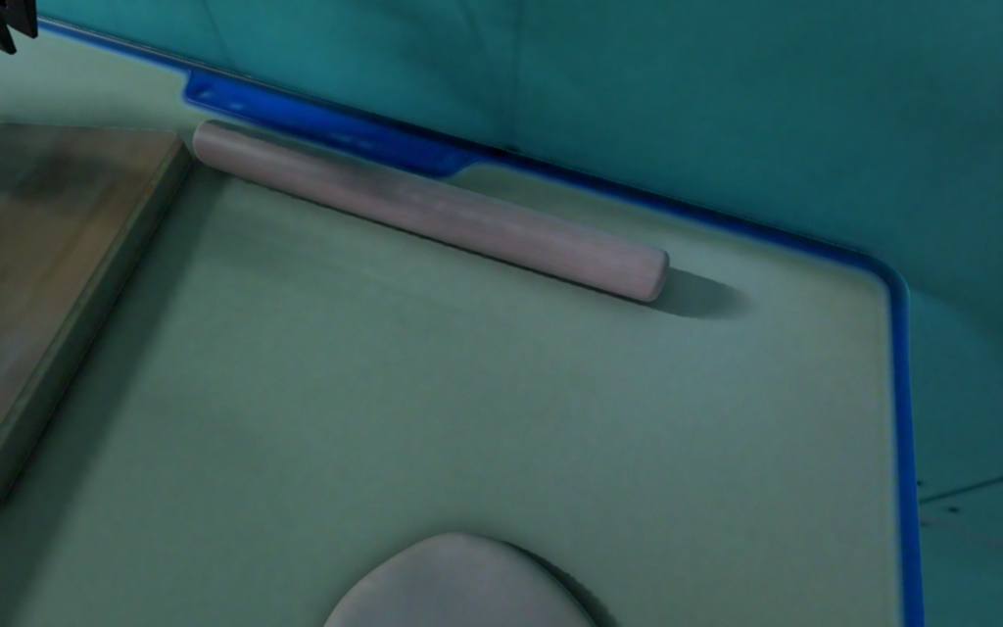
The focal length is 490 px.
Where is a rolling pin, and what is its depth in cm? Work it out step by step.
Position in the image: (560, 241)
Edge pixels: (193, 137), (666, 278)
Size in the image = sqrt((666 - 193)^2 + (278 - 137)^2) = 494 px
True size ≈ 24.1 cm
Depth = focal length * true size / size in the image = 490 * 24.1 / 494 = 23.9 cm
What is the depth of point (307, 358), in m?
0.211
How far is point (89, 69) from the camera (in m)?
0.319
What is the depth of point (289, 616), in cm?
16.1
